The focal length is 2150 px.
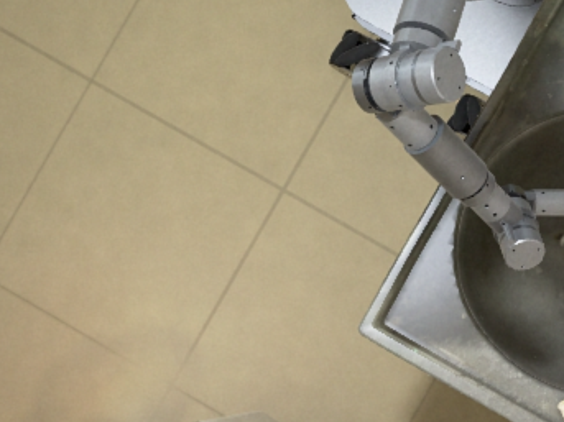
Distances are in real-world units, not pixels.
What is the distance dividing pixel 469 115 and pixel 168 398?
83.2cm

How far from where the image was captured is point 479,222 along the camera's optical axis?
11.717 ft

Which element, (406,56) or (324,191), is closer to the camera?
(406,56)

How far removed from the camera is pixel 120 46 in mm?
4367

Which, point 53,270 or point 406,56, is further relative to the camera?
point 53,270

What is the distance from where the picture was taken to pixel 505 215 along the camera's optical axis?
3044 mm

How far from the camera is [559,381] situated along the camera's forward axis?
349.5 cm

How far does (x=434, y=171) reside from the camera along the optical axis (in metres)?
2.962

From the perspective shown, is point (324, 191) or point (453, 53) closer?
point (453, 53)

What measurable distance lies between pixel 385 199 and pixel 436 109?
0.207 meters

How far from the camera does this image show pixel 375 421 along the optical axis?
425.9 cm

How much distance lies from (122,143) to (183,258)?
26.4 centimetres

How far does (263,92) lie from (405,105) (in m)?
1.520

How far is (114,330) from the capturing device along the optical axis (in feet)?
14.207

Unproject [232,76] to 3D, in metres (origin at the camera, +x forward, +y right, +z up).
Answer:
(4.337, -0.099, 0.271)

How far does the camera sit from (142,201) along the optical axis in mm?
4341

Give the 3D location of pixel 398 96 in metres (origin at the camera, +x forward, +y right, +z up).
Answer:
(2.813, 0.153, 0.150)

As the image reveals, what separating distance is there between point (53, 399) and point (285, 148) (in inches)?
26.97

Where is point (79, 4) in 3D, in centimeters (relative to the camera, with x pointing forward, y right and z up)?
(438.3, -40.9, 41.9)

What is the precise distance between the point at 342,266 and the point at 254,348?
241mm

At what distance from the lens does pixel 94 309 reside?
4338mm
